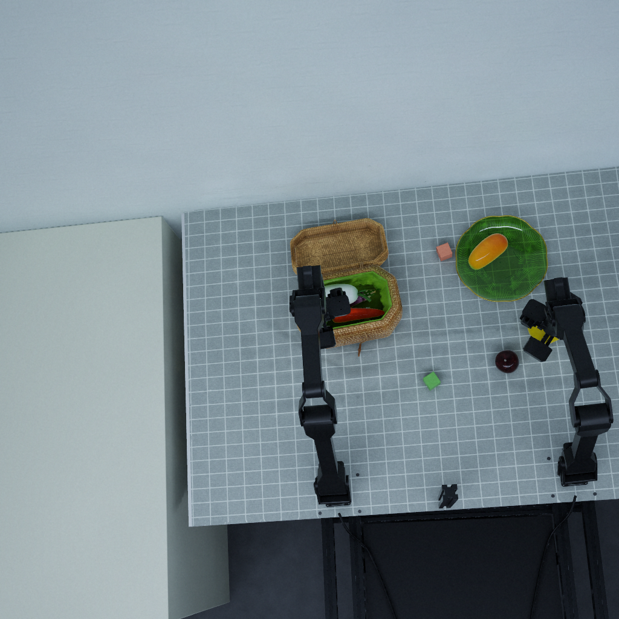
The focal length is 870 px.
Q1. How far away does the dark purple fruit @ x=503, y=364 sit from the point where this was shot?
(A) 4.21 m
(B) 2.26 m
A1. (B) 2.26 m

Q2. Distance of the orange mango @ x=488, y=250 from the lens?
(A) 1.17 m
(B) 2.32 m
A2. (B) 2.32 m

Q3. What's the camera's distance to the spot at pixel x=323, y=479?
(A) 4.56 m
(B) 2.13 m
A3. (B) 2.13 m

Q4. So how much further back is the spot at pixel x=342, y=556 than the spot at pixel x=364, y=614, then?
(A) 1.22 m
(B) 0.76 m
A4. (B) 0.76 m

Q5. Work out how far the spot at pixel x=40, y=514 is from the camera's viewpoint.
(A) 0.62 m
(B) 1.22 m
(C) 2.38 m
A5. (C) 2.38 m

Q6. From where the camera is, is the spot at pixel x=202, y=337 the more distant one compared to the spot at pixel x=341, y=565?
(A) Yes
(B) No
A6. (B) No

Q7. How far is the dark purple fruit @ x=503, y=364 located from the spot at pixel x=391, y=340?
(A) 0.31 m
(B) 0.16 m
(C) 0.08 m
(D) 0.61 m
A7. (A) 0.31 m

